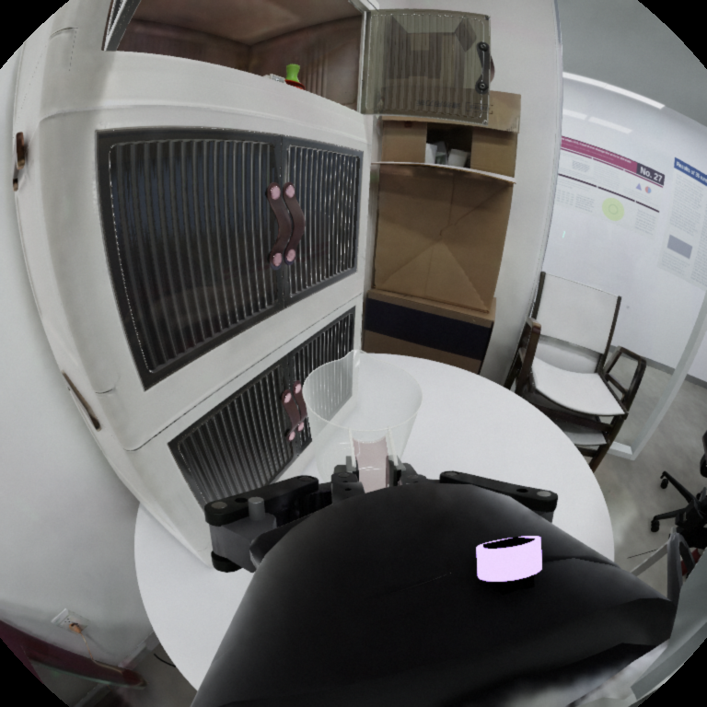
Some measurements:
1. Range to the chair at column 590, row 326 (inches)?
Approximately 48.1 inches.
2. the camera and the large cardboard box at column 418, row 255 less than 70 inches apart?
Yep.
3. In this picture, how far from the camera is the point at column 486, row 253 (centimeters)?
Approximately 108.3 centimeters.
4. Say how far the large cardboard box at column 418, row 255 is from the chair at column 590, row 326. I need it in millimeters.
Approximately 934 millimeters.
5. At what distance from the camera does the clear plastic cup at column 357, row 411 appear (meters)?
Approximately 0.267 meters.
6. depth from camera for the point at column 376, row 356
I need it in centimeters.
Approximately 88.8 centimeters.
